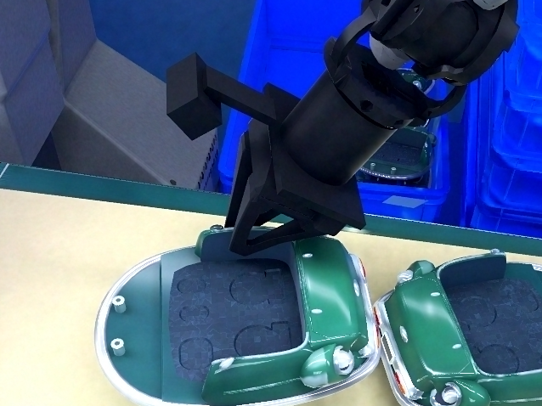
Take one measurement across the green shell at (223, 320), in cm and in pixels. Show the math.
Real size ~ 19.1 cm
Endpoints: (95, 346), (369, 292)
Size in pixels = sqrt((369 - 95)**2 + (346 - 292)**2) = 279 px
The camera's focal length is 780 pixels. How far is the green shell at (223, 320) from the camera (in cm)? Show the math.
Distance = focal length * real size / size in pixels = 780 * 19.1 / 279 = 53.4 cm
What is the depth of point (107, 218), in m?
0.70
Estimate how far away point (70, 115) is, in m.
1.18
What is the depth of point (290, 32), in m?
1.75
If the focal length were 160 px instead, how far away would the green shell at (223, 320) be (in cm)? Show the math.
Distance = focal length * real size / size in pixels = 160 * 19.1 / 279 = 11.0 cm
